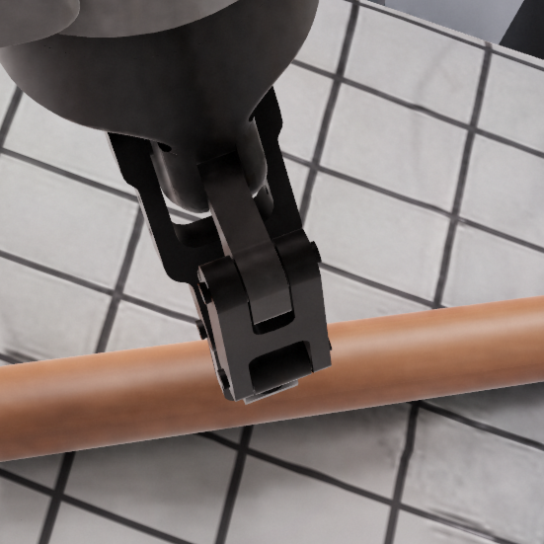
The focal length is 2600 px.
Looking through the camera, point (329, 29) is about 85.2 centimeters away.
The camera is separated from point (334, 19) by 85.6 centimeters.
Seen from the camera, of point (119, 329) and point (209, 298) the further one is point (119, 329).
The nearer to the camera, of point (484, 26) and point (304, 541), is point (304, 541).
